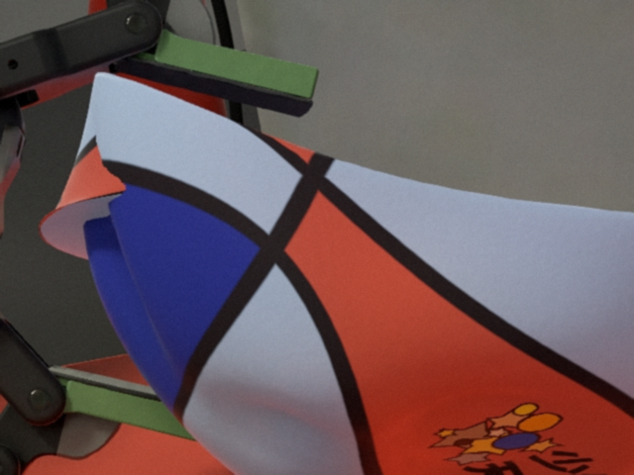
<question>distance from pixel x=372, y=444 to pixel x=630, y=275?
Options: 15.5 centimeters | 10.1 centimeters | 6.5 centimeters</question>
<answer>6.5 centimeters</answer>
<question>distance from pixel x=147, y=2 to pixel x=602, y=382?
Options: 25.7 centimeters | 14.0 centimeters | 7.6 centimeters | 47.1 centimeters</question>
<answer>14.0 centimeters</answer>
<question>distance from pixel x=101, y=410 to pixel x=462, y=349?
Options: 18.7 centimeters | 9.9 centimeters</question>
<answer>9.9 centimeters</answer>
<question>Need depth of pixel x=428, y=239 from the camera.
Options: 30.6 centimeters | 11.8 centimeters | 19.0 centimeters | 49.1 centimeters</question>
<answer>49.1 centimeters</answer>
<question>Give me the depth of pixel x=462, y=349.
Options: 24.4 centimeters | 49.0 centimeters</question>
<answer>49.0 centimeters</answer>
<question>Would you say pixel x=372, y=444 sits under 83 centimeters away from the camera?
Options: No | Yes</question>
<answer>Yes</answer>
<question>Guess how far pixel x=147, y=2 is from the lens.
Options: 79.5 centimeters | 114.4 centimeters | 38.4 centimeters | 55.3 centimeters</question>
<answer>55.3 centimeters</answer>
